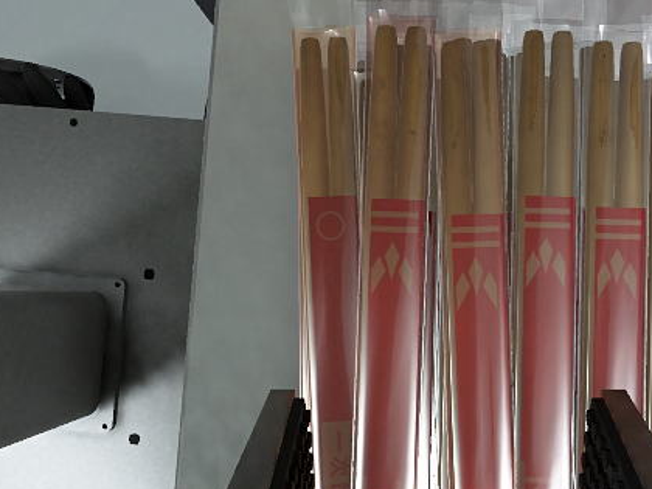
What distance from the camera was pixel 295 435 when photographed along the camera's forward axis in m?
0.122

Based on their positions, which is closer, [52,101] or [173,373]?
[173,373]

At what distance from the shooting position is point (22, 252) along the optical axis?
0.876 m

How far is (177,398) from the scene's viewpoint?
2.770ft

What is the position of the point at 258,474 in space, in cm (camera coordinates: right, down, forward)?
(-1.0, 3.5, 11.2)

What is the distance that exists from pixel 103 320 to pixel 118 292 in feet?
0.115

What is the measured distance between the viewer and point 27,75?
104.0 centimetres

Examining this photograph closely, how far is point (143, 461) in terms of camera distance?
0.844 metres

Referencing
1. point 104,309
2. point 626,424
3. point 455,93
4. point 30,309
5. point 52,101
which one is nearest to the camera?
point 626,424

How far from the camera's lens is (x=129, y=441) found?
847 millimetres

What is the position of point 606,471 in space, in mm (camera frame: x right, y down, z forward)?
(47, 38, 117)

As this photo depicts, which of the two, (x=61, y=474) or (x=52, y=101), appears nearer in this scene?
(x=61, y=474)

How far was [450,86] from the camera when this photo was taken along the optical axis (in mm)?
148

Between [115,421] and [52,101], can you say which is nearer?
[115,421]

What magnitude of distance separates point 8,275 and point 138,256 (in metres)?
0.144

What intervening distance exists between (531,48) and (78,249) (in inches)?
30.99

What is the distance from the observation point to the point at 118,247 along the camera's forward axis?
864mm

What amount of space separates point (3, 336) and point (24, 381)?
0.191 feet

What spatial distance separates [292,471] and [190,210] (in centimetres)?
76.0

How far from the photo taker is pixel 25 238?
0.877 metres

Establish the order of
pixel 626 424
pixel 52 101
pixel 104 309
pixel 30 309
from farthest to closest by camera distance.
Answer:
pixel 52 101, pixel 104 309, pixel 30 309, pixel 626 424

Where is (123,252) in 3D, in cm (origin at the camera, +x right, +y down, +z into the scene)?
(-22.8, 1.0, 86.3)

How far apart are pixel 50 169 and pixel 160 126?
0.444 ft
